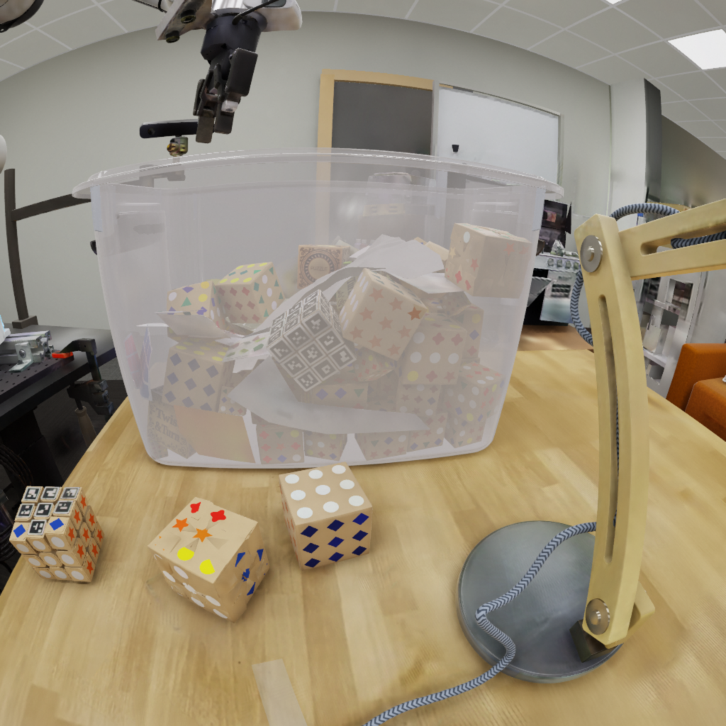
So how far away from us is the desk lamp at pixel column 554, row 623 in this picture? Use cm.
~17.9 cm.
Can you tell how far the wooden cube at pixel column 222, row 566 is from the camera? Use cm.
~18.2 cm.
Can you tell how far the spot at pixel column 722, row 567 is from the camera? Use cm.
~18.6 cm.
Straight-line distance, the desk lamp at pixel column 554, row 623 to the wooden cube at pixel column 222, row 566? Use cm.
~21.8 cm.
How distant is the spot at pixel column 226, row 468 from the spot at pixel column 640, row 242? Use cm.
~39.0 cm.
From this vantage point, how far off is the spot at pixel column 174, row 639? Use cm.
~17.2 cm.
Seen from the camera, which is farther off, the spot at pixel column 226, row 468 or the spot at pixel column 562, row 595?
The spot at pixel column 226, row 468.
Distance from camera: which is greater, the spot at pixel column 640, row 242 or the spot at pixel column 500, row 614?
The spot at pixel column 500, row 614.
